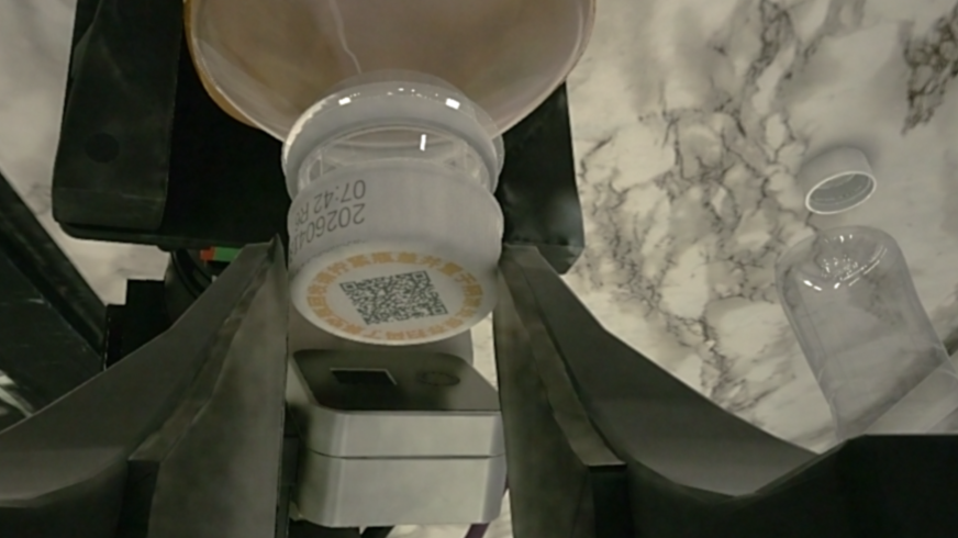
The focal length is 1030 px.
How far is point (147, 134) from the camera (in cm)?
20.8
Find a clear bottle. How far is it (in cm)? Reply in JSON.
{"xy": [851, 270], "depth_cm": 49.4}
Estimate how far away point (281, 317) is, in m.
0.145
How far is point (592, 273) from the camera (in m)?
0.522
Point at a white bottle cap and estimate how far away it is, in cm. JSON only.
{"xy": [390, 217], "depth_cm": 13.0}
